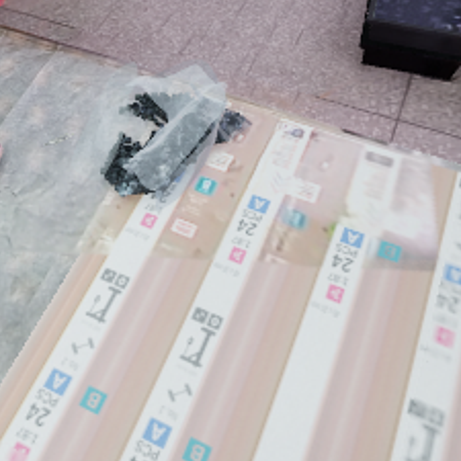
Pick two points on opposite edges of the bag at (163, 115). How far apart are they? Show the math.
Real size ≈ 16.4 cm
Edge pixels: (104, 175), (210, 69)
Size in the image = √((210 − 104)² + (175 − 69)²) = 150 px
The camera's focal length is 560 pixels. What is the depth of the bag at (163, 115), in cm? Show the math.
Distance = focal length × real size / size in the image = 560 × 16.4 / 150 = 61.2 cm
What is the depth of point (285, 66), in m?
1.728
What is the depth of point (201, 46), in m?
1.801
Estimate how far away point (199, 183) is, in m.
0.595
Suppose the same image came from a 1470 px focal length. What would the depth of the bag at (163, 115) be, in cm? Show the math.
Distance = focal length × real size / size in the image = 1470 × 16.4 / 150 = 160.7 cm
